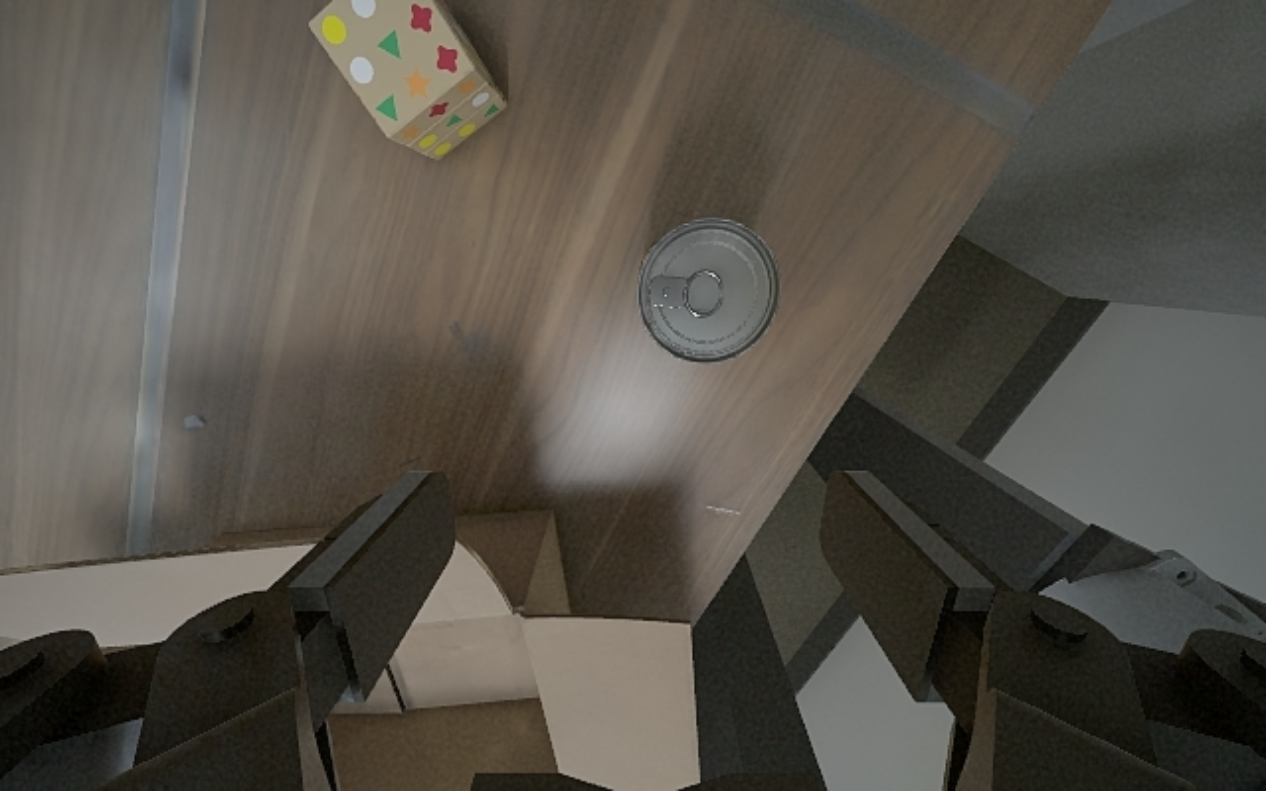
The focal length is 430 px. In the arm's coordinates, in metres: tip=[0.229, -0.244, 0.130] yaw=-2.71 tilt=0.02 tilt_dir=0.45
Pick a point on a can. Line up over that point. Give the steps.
Can: pixel (709, 297)
Going straight down, the gripper lands at: (639, 335)
Error right in the image ≈ 0.033 m
Error up in the image ≈ 0.036 m
Image right, in the arm's axes = (cos(yaw), sin(yaw)) = (cos(-2.71), sin(-2.71)) = (-0.908, -0.418)
Image up, in the arm's axes = (-sin(yaw), cos(yaw)) = (0.418, -0.908)
Move = error right × image right + error up × image up = 0.033 × (-0.908, -0.418) + 0.036 × (0.418, -0.908) = (-0.015, -0.046) m
Target = tip + move = (0.229, -0.244) + (-0.015, -0.046) = (0.214, -0.290) m
Distance to move = √((-0.015)² + (-0.046)²) = 0.048 m
Lined up before the move (within 0.02 m)? 0.048 ≥ 0.02, so no
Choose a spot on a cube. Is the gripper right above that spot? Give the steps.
Cube: pixel (408, 60)
Going straight down, the gripper lands at: (639, 335)
Error right in the image ≈ -0.113 m
Error up in the image ≈ 0.144 m
Image right, in the arm's axes = (cos(yaw), sin(yaw)) = (cos(-2.71), sin(-2.71)) = (-0.908, -0.418)
Image up, in the arm's axes = (-sin(yaw), cos(yaw)) = (0.418, -0.908)
Move = error right × image right + error up × image up = -0.113 × (-0.908, -0.418) + 0.144 × (0.418, -0.908) = (0.163, -0.084) m
Target = tip + move = (0.229, -0.244) + (0.163, -0.084) = (0.392, -0.328) m
Distance to move = √(0.163² + (-0.084)²) = 0.183 m
Lined up (within 0.02 m)? 0.183 ≥ 0.02, so no
